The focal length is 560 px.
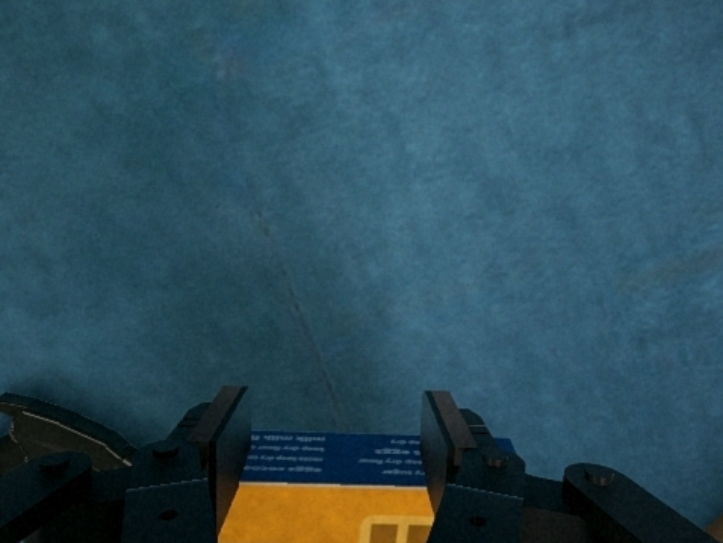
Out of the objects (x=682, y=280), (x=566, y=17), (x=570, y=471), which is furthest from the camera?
(x=682, y=280)

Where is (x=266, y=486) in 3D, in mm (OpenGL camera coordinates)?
(-24, -54, -140)

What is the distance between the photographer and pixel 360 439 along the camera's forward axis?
0.160m

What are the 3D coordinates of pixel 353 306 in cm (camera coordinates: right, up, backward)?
(-0.4, -1.7, -27.3)

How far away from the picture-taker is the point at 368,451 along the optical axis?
0.507 ft

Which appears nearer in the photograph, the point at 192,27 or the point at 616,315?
the point at 192,27

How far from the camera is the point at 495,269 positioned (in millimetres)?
269

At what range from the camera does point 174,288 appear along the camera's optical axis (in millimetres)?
273

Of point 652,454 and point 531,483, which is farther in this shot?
point 652,454

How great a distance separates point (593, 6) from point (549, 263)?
0.116 meters

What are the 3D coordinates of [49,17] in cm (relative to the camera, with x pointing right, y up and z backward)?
(-13.9, 11.3, -24.9)

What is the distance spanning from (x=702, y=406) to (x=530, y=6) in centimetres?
21.3

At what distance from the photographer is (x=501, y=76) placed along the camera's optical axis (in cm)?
25.1

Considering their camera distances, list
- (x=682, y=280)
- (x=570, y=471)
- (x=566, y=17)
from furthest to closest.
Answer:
1. (x=682, y=280)
2. (x=566, y=17)
3. (x=570, y=471)

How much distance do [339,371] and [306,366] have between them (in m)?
0.017

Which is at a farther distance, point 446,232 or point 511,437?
point 511,437

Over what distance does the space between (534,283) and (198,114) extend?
0.178 metres

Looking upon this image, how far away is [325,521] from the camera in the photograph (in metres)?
0.144

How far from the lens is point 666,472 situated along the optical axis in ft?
0.947

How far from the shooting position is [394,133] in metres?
0.256

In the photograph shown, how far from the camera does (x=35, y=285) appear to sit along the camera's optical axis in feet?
0.897

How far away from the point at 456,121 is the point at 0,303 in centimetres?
23.8

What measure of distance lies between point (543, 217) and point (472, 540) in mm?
210
